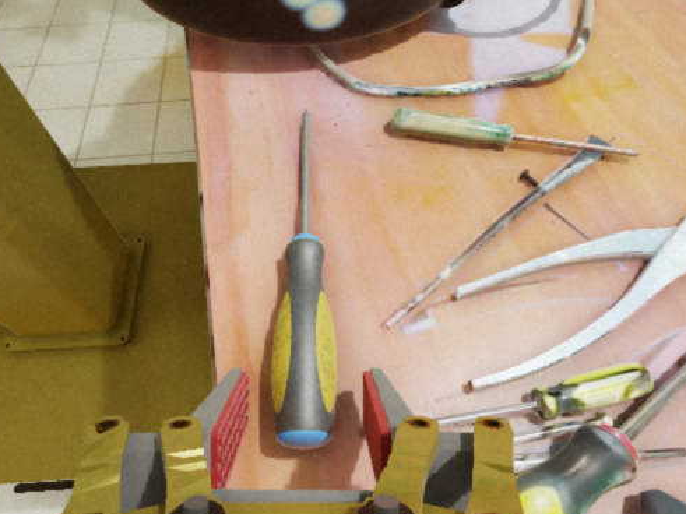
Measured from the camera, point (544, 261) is 25 cm away.
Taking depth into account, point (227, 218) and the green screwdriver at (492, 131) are 17 cm apart.
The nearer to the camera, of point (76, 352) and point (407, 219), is point (407, 219).
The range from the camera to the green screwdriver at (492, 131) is 28 cm.
